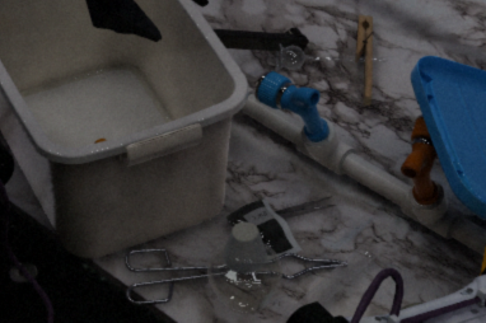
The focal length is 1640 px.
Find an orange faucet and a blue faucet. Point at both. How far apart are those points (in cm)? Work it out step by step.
Orange faucet: at (424, 154), depth ~ 169.4 cm
Blue faucet: at (297, 101), depth ~ 176.4 cm
Offset across the image ~ 14.0 cm
Depth offset = 176.4 - 169.4 = 7.0 cm
Distance = sqrt(offset across the image**2 + depth offset**2) = sqrt(14.0**2 + 7.0**2) = 15.7 cm
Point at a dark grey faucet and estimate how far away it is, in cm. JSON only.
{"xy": [286, 41], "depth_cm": 199.1}
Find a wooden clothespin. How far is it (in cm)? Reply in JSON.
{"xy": [364, 23], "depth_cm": 205.2}
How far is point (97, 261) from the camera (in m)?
1.759
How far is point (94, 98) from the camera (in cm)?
195.2
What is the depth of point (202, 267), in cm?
174.5
